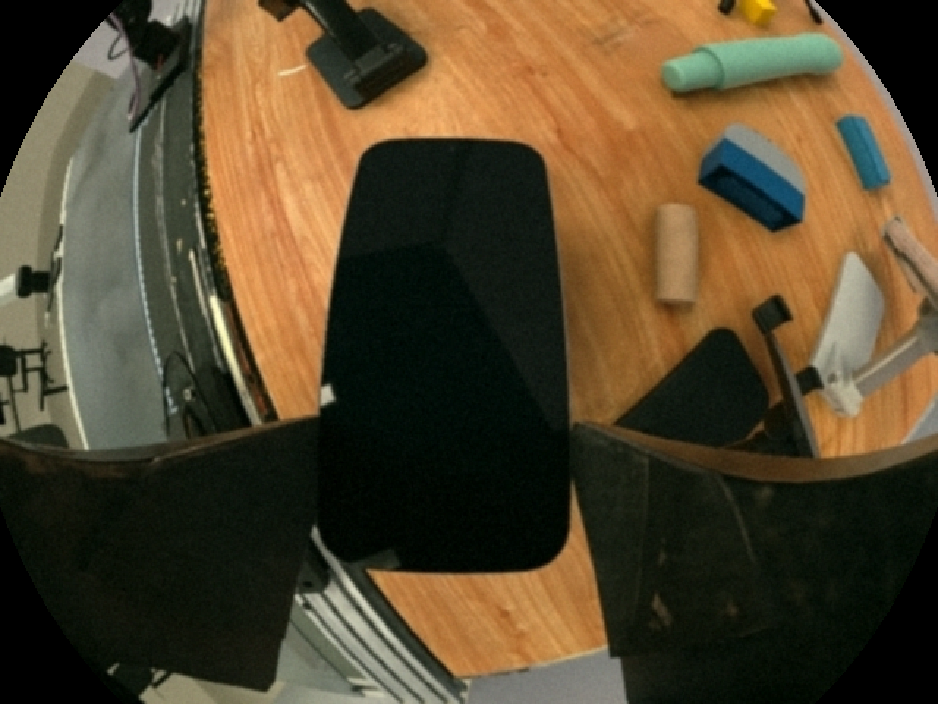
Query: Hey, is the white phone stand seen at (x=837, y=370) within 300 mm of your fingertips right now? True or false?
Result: True
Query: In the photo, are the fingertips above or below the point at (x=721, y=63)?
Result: Below
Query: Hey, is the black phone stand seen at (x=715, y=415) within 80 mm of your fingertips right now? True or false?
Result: False
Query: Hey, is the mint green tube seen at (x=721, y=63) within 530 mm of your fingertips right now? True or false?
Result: True
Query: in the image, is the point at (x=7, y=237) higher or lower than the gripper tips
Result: Higher
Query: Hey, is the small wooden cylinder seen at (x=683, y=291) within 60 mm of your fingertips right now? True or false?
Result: False
